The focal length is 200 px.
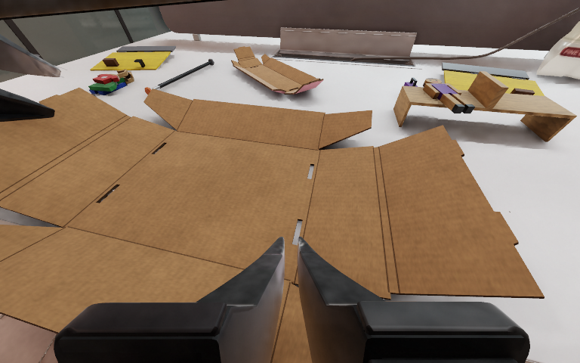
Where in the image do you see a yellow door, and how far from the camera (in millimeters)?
(150, 55), 517 millimeters

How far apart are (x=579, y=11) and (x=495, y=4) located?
0.578 feet

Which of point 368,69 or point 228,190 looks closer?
point 228,190

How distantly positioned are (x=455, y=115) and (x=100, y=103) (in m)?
0.53

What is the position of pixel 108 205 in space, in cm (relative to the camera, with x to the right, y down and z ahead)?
(-17.6, 2.3, 19.0)

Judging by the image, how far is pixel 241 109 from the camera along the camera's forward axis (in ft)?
0.95

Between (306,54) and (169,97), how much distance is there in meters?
0.44

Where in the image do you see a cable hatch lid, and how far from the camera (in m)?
(331, 46), 0.569 m

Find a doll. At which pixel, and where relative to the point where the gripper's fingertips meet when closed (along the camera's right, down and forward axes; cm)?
[442, 94], offset (20.3, -15.0, 15.3)

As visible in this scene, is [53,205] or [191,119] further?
[191,119]

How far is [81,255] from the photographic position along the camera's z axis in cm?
14.9

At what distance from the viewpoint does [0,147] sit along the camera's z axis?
19.1cm

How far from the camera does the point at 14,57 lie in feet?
0.62

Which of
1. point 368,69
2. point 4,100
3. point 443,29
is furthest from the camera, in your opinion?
point 443,29

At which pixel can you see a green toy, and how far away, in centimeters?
[96, 86], 36.6 centimeters

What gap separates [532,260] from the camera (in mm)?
156

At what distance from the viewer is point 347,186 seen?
195 mm

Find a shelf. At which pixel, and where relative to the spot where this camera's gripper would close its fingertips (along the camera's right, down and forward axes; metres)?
(553, 118), offset (0.348, -0.117, 0.152)

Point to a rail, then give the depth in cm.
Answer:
(209, 62), 48.4 cm

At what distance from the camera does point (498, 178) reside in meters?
0.22

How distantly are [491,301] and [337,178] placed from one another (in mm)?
143

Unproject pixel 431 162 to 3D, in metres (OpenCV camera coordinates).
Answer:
(0.123, -0.016, 0.170)

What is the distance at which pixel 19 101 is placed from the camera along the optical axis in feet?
0.50
